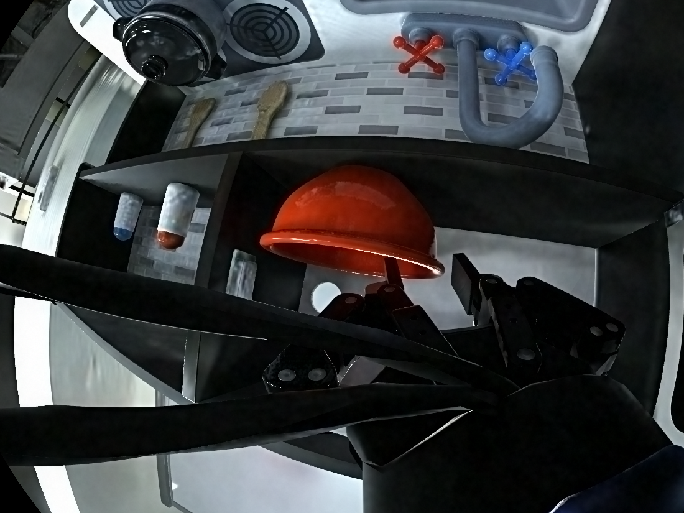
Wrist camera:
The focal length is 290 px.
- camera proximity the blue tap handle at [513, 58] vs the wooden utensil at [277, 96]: The blue tap handle.
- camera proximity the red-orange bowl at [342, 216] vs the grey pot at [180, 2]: The red-orange bowl.
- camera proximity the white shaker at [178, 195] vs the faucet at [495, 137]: The faucet.
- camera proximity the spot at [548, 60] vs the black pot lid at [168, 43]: The spot at [548, 60].
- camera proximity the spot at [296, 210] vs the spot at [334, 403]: The spot at [334, 403].
